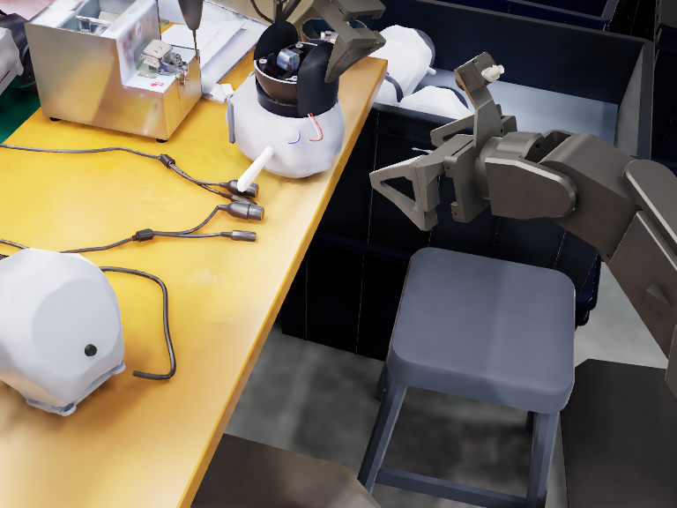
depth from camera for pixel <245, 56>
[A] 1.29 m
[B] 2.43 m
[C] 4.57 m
[A] 1.29 m
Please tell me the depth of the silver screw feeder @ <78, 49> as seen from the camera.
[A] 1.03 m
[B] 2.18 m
[A] 1.03 m
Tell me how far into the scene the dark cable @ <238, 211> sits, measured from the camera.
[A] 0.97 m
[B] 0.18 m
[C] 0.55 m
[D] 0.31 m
[A] 0.97 m
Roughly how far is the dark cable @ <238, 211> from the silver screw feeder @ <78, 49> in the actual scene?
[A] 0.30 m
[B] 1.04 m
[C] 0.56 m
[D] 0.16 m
[A] 0.30 m
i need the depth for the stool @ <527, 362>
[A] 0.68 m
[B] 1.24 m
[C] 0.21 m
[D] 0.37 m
[B] 1.24 m
